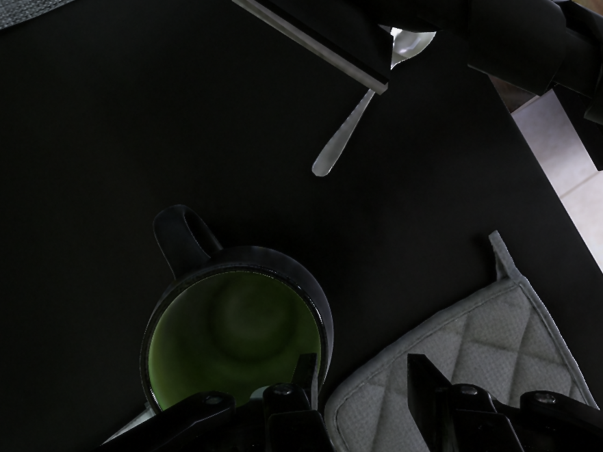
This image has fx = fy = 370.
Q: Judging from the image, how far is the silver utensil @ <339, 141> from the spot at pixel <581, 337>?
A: They're about 271 mm apart.
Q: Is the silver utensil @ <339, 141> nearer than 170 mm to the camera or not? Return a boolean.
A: false
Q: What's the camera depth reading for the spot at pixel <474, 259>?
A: Estimated at 301 mm.
